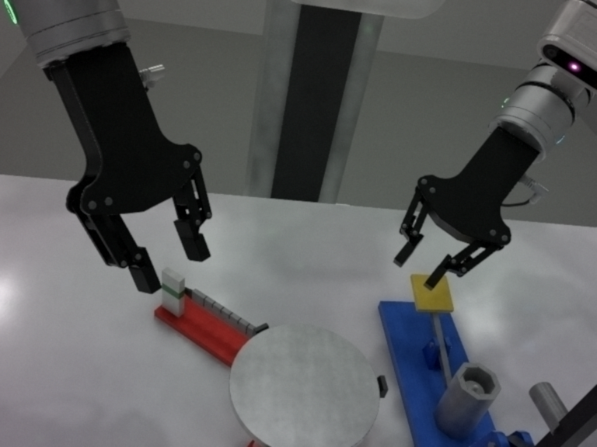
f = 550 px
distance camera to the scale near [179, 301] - 517 mm
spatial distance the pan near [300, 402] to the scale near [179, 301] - 198 mm
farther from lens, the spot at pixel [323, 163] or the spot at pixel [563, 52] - the spot at pixel [323, 163]
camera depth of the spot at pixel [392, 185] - 2106 mm
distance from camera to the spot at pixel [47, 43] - 294 mm
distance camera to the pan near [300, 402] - 362 mm
